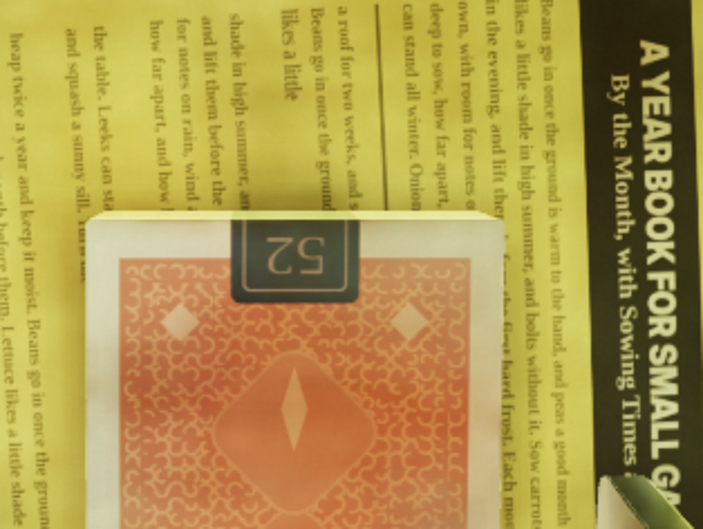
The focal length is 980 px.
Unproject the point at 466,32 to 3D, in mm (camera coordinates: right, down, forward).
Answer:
(20, -40, 169)

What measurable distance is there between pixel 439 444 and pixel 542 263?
0.125ft

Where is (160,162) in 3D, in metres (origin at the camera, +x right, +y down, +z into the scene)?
(-0.033, -0.018, 0.167)

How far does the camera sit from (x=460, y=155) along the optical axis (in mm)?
172

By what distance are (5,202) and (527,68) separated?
94mm

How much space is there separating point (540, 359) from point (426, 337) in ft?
0.101

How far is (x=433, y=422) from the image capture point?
159 mm

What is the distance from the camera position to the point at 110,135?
6.52 inches

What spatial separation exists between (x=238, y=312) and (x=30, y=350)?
1.68 inches

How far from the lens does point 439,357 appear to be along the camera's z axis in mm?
158

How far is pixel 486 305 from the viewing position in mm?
158

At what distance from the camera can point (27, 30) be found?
0.162m

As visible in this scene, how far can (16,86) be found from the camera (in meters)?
0.163

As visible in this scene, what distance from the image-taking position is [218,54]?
0.165m

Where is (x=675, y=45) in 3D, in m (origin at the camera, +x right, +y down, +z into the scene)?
(0.056, -0.038, 0.173)

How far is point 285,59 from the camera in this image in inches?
6.56

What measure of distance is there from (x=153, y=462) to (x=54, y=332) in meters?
0.032

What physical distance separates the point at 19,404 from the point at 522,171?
97 mm
